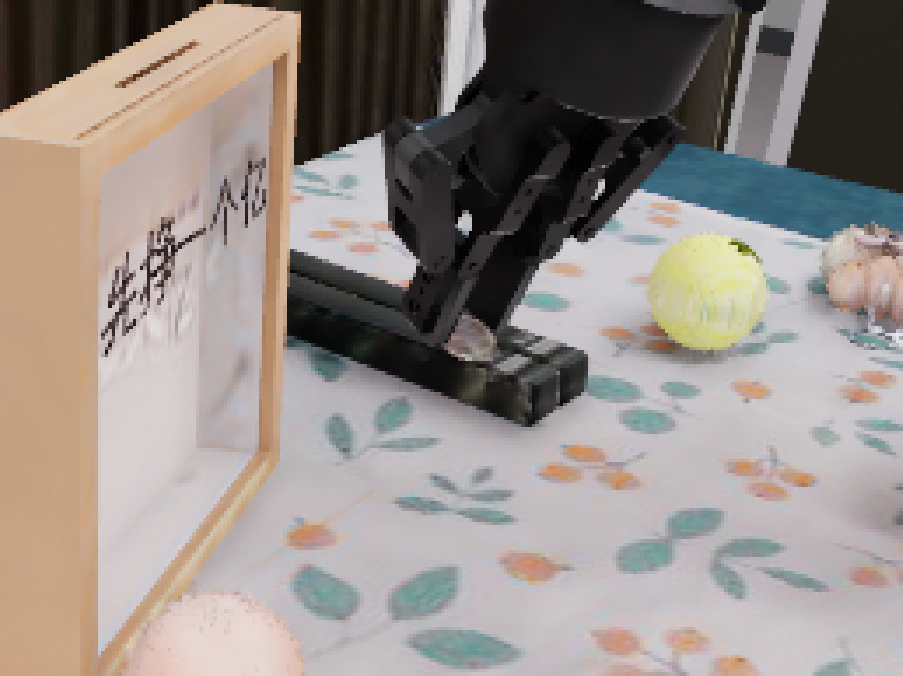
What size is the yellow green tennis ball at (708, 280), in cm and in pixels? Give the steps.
Real span: about 6.8 cm
Endpoints: (708, 232), (708, 350)
Span in pixels = 350 - 232 = 118 px
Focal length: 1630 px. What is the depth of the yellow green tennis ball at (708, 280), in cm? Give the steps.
Distance = focal length * real span / span in pixels = 1630 * 6.8 / 118 = 93.9 cm
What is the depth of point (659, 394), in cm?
90.3
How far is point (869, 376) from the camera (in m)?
0.949
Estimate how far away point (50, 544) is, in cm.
56.7
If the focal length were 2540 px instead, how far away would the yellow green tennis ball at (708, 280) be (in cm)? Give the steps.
Distance = focal length * real span / span in pixels = 2540 * 6.8 / 118 = 146.4 cm
